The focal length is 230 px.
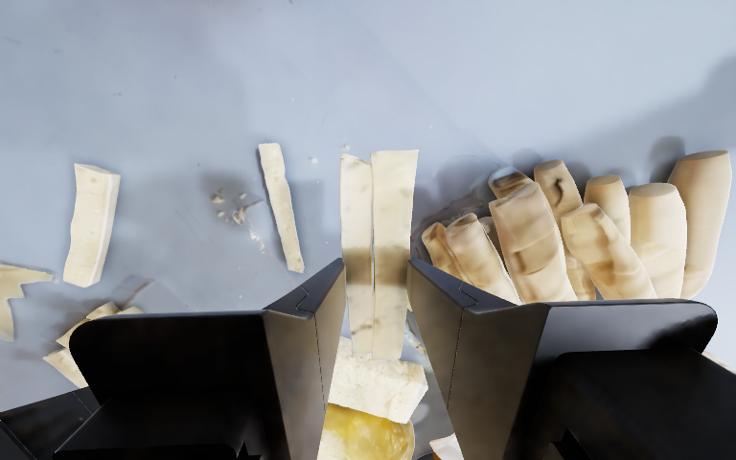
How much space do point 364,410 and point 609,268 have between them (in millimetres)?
233

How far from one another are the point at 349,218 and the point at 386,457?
253mm

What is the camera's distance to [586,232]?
0.537 ft

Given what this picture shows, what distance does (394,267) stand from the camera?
10.0 centimetres

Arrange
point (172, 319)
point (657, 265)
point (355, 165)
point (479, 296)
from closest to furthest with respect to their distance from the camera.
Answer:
point (172, 319), point (479, 296), point (355, 165), point (657, 265)

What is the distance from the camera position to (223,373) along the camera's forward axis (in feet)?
0.12

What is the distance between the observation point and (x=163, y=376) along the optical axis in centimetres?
3.5

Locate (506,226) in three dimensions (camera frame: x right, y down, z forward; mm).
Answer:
(94, -2, 155)

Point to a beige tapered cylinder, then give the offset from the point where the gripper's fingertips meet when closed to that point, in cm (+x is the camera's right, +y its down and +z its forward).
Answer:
(599, 238), offset (16.1, -1.2, 5.3)

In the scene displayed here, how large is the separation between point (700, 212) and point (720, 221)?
1.7cm

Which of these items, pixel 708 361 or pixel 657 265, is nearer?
pixel 708 361

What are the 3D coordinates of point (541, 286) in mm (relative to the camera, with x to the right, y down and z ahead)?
(120, 39, 157)

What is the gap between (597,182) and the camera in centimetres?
16.9

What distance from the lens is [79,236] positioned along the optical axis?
167mm

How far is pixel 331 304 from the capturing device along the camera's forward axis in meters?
0.07

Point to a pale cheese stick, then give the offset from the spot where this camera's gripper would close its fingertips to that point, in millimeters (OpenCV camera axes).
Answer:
[353, 252], offset (-9, -9, -14)

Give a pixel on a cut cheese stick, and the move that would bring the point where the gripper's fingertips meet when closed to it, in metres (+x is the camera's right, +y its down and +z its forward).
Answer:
(396, 178), offset (0.008, -0.037, -0.023)

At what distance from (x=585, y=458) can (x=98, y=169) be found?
0.26 m

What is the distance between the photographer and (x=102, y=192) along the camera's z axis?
0.16 m

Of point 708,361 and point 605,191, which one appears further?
point 605,191
